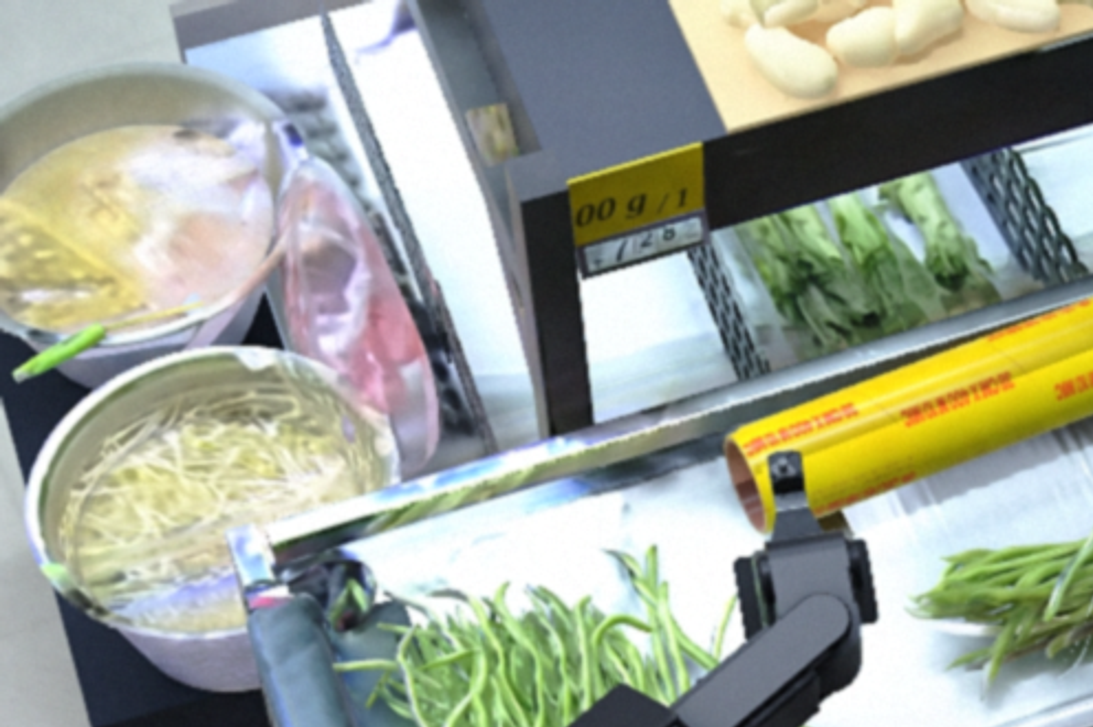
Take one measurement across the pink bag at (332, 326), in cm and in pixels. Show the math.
Physical size ≈ 11.1 cm
Edge pixels: (293, 343), (402, 297)
Size in pixels = sqrt((402 - 293)^2 + (343 - 297)^2) = 118 px
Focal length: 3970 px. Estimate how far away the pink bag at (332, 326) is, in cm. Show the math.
Distance from the camera = focal length * physical size / size in pixels = 3970 * 11.1 / 118 = 373.4 cm
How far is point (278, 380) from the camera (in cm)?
359.5
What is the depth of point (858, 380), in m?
3.30
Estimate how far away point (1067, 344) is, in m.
3.24
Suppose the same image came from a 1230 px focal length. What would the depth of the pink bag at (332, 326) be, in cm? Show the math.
Distance from the camera = focal length * physical size / size in pixels = 1230 * 11.1 / 118 = 115.7 cm
